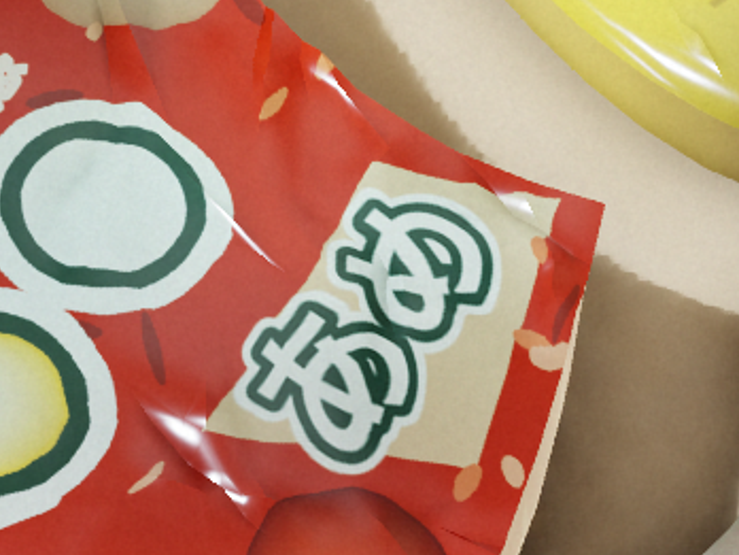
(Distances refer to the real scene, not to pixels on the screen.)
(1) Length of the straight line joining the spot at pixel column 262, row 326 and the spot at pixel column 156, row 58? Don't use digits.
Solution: Four centimetres
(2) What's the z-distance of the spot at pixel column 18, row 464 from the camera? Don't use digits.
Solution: Thirty-nine centimetres
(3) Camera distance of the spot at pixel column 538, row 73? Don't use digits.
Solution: Forty-seven centimetres
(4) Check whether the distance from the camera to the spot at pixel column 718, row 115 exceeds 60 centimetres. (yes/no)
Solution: No
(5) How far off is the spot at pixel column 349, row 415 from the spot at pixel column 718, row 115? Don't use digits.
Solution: Eight centimetres
